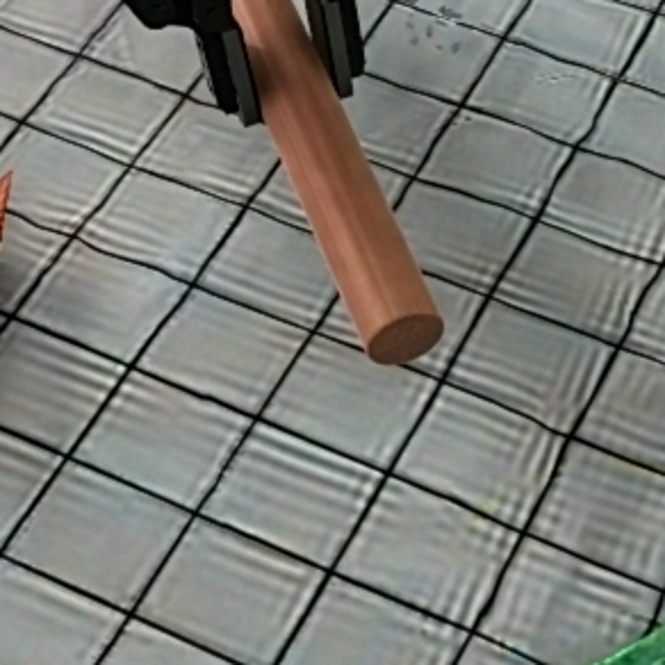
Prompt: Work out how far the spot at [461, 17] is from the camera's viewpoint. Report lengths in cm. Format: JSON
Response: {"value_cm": 67.7}

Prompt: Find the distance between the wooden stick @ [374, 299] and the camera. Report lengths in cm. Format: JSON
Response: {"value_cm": 53.5}

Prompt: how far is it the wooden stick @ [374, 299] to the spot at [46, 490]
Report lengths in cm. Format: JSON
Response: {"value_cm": 12.3}

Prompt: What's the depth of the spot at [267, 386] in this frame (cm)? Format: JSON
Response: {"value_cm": 58.3}

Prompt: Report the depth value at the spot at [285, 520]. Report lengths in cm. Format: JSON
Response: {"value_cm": 55.4}

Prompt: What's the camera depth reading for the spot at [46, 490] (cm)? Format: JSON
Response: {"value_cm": 56.5}

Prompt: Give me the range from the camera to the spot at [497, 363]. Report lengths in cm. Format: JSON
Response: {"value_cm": 58.3}

